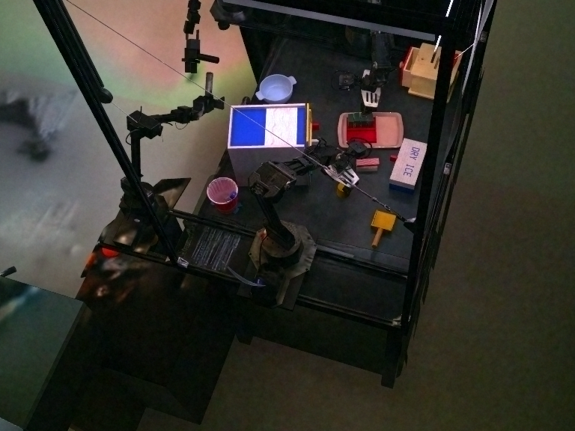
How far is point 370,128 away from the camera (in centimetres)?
245.7

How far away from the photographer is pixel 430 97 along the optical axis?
2.505 meters

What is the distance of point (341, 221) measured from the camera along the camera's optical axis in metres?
2.307

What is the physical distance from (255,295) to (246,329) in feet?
2.349

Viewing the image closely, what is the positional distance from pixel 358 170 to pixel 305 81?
44.3 cm

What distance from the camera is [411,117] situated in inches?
97.66

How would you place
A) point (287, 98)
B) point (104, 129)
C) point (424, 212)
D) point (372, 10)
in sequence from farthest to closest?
point (287, 98) > point (104, 129) > point (424, 212) > point (372, 10)

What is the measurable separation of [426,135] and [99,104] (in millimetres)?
1277

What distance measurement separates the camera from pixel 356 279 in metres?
2.206

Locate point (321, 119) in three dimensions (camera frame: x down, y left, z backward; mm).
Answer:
(-345, -122, -2510)

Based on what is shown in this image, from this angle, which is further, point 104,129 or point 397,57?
point 397,57

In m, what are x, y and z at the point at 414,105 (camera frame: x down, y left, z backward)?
(-0.392, -0.454, -2.504)

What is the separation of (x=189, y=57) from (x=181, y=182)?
0.464m

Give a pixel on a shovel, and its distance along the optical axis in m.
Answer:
(387, 225), 2.282 m

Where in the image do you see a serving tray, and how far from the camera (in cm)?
(392, 123), 247.4 cm

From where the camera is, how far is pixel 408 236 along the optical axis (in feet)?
7.415

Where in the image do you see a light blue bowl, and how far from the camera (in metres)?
(272, 90), 2.588 metres

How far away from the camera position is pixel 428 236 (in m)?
2.240

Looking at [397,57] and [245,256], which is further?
[397,57]

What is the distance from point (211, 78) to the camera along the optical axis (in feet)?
7.782
